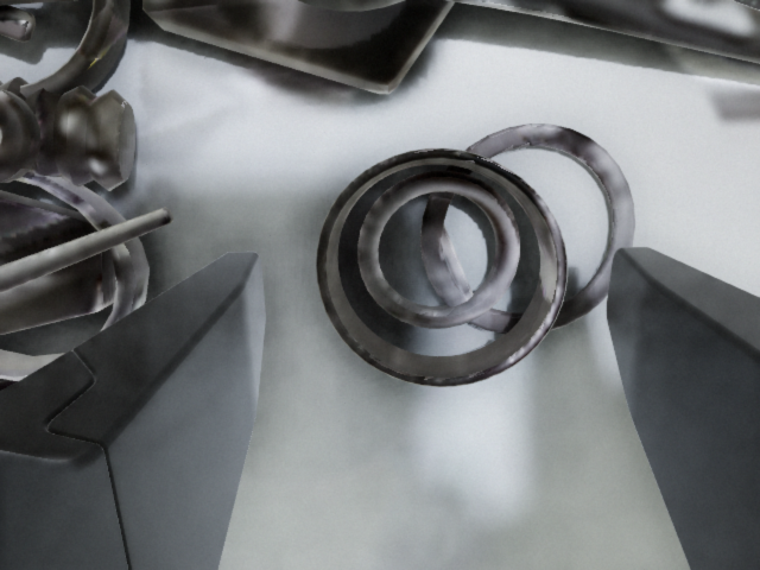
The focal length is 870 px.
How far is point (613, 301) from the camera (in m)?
0.111
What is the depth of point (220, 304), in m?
0.090
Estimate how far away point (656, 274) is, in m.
0.098
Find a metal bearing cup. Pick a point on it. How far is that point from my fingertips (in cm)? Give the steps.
Where the fingertips would meet: at (436, 288), depth ≈ 11.4 cm
Metal bearing cup: at (461, 302), depth ≈ 13.0 cm
Ahead = object depth − fingertip depth = 13.0 − 11.4 = 1.6 cm
Right of the fingertips ≈ 0.5 cm
Down from the fingertips ≈ 0.2 cm
Distance = √(ahead² + right² + down²) = √(1.6² + 0.5² + 0.2²) = 1.7 cm
